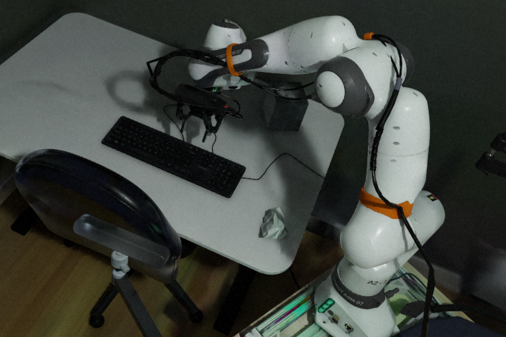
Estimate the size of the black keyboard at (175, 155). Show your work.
True size: about 45.4 cm
Opposite edges: (110, 128), (238, 183)
Size in the image = sqrt((238 - 110)^2 + (183 - 128)^2) = 139 px
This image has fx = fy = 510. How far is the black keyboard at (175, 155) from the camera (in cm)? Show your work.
Depth = focal length * true size / size in the image = 510 * 45.4 / 139 = 166.6 cm
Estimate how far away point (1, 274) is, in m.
2.081
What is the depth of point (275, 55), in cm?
109.2
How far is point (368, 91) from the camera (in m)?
0.925
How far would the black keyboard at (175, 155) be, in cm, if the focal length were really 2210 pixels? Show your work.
Depth = focal length * true size / size in the image = 2210 * 45.4 / 139 = 721.8 cm
